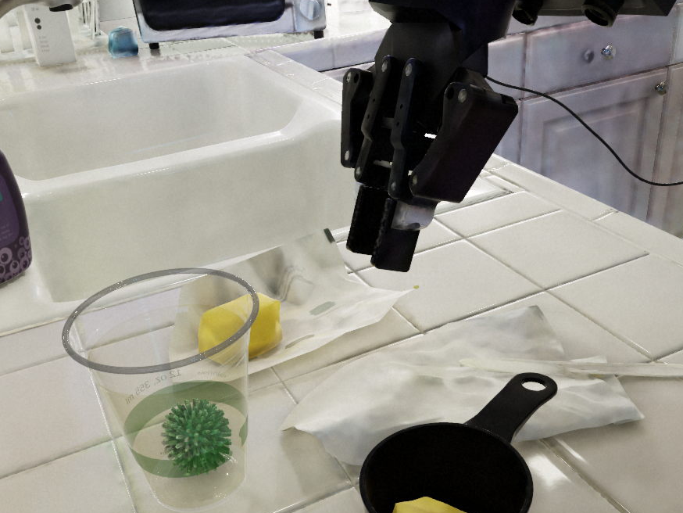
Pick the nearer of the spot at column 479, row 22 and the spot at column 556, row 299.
The spot at column 479, row 22.
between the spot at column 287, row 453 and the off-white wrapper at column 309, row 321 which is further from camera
The off-white wrapper at column 309, row 321 is the farther one.
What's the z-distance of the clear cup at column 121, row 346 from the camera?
Looks like 398 millimetres.
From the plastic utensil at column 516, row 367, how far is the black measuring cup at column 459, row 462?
My estimate is 134 millimetres.
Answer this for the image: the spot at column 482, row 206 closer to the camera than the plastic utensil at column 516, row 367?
no
